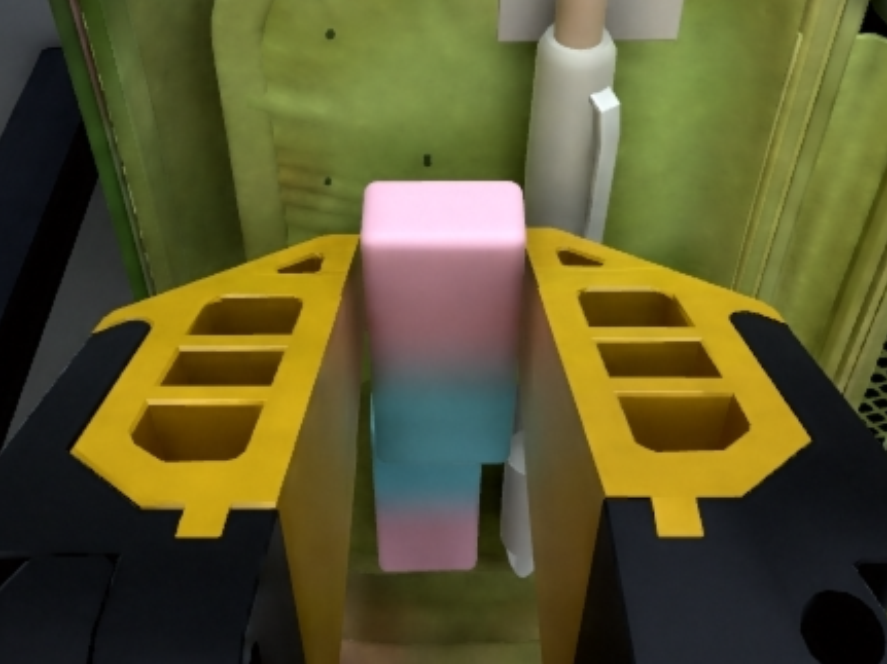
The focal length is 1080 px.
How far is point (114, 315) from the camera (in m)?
0.117
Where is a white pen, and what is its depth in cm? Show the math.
Pixel: (566, 124)
Endpoints: (533, 91), (617, 99)
Size in the image = sqrt((617 - 533)^2 + (99 - 91)^2) = 84 px
Physical size ≈ 1.1 cm
Depth = focal length * physical size / size in the image = 1080 * 1.1 / 84 = 14.1 cm
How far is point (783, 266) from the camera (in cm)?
16.5
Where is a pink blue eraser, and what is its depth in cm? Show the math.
Pixel: (433, 253)
Endpoints: (366, 322), (520, 322)
Size in the image = 520 - 366 = 154 px
Physical size ≈ 1.9 cm
Depth = focal length * physical size / size in the image = 1080 * 1.9 / 154 = 13.3 cm
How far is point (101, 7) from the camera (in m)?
0.133
